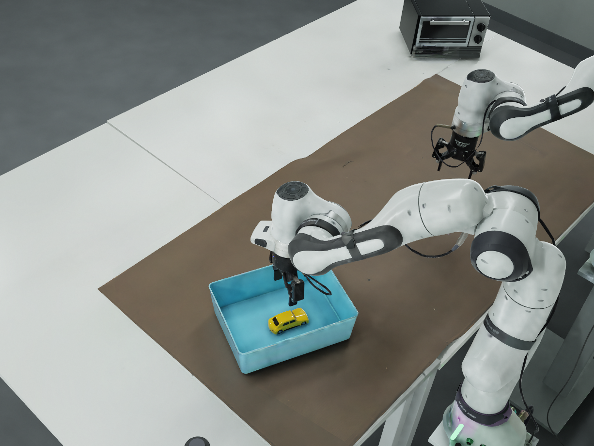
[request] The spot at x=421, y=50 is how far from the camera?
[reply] Roughly 9.5 ft.
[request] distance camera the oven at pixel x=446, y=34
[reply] Roughly 9.3 ft.
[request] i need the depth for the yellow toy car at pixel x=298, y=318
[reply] Roughly 6.2 ft.
